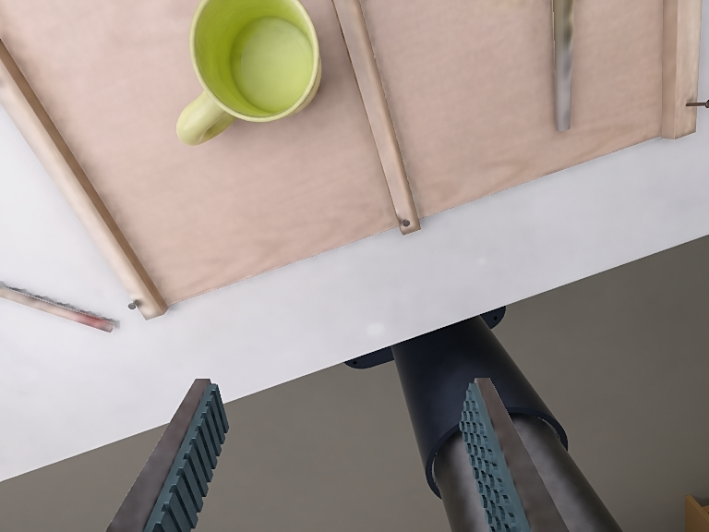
Q: Which sits further from the lens, the thin stick at [29, 300] or pixel [179, 61]?
A: the thin stick at [29, 300]
Q: What is the distance between the camera and the yellow-green mug at [282, 66]? Spell it out.
A: thirty-one centimetres
Q: Camera-to-pixel [430, 124] range? Spell it out.
A: thirty-four centimetres
